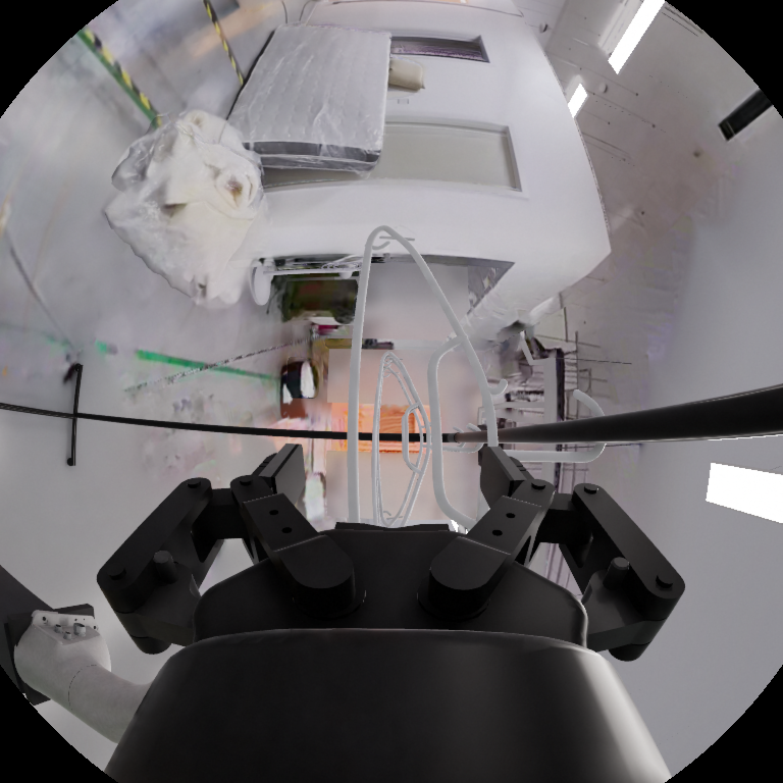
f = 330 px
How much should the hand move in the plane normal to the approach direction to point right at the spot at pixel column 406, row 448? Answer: right: 0.022 meters, down: 0.158 meters
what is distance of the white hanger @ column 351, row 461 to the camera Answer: roughly 0.223 meters
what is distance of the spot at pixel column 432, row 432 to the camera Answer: roughly 0.230 meters
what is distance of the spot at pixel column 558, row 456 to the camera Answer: roughly 0.222 meters
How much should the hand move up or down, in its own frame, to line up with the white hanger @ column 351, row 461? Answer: down: 0.030 meters
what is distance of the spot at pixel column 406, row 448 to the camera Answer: roughly 0.588 meters
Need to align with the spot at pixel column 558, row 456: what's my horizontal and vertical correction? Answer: right: 0.124 meters, down: 0.030 meters
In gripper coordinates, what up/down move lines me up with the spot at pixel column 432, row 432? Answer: down: 0.013 meters
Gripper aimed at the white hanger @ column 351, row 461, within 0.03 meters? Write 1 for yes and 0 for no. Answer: 0
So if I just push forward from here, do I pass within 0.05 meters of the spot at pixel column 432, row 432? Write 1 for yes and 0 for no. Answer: 1
